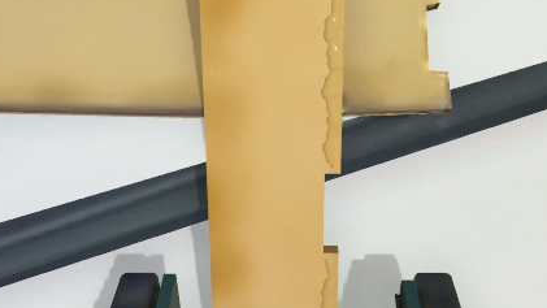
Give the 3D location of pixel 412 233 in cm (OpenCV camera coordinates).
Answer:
(2.7, 1.5, 12.7)

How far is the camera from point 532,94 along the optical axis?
0.382 ft

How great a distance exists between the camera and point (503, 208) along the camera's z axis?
128 mm

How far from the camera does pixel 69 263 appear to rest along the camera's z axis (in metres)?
0.127

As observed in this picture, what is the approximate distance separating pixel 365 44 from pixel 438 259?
0.156ft

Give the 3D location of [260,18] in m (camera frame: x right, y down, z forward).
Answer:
(-0.002, -0.020, 0.094)

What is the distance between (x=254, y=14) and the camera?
9.4 cm

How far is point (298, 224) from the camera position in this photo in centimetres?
10.6

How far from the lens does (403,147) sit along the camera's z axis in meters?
0.121

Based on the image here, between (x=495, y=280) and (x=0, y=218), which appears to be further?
(x=495, y=280)

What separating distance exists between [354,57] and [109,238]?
0.173 feet

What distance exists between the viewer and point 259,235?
0.107 meters

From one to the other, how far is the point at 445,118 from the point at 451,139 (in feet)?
0.050

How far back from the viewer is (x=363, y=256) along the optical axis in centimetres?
12.7

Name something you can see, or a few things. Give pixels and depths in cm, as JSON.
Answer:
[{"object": "tan wooden strip", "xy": [269, 79], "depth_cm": 9.7}]

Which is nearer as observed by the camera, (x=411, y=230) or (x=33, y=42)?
(x=33, y=42)
